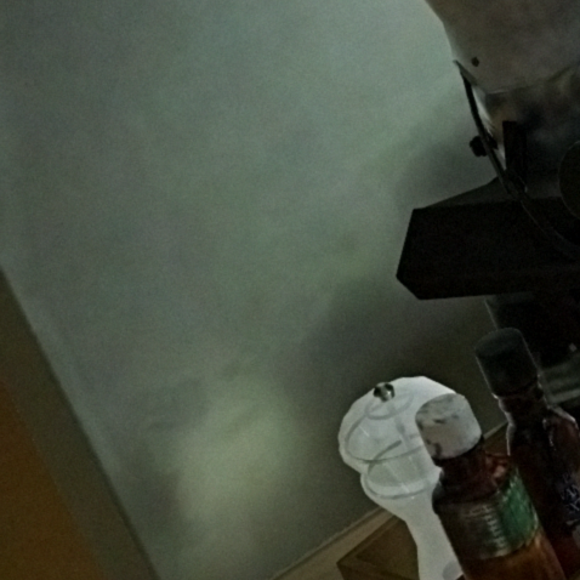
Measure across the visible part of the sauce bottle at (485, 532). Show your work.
Actual span ≈ 4.5 cm
Edges: (451, 548), (536, 511)
Span in pixels = √((536 − 451)² + (548 − 511)²) = 93 px
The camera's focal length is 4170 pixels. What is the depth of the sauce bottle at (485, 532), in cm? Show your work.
Distance from the camera = focal length × actual span ÷ span in pixels = 4170 × 4.5 ÷ 93 = 201.8 cm
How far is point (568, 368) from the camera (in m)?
2.089
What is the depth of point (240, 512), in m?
2.205
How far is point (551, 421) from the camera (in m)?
2.027
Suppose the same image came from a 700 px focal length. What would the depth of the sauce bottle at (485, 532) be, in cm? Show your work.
Distance from the camera = focal length × actual span ÷ span in pixels = 700 × 4.5 ÷ 93 = 33.9 cm
